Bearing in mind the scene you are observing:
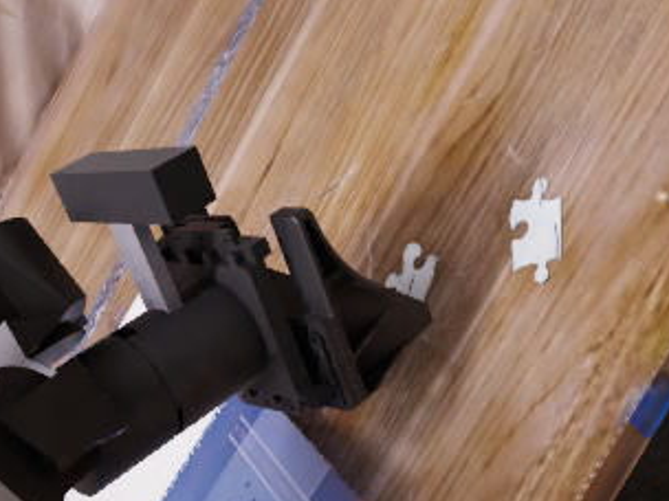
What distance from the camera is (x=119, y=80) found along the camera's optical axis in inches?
39.11

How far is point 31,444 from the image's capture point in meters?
0.40

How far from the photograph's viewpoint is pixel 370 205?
0.69 m

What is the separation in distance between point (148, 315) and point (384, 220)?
0.21m

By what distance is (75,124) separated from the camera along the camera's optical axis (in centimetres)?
102.4

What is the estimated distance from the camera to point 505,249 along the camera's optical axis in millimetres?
594

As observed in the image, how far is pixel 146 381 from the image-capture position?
18.87 inches

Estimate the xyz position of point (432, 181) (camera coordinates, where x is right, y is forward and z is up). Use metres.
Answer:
(0.056, 0.655, 0.040)

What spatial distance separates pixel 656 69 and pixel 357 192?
200 millimetres

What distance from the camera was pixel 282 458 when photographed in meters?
0.61

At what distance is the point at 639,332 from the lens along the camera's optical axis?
1.694 feet

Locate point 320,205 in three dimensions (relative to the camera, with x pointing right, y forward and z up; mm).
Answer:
(-10, 720, 29)

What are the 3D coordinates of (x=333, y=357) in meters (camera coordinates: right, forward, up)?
(-0.001, 0.516, -0.050)

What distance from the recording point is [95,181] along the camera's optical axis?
1.619ft
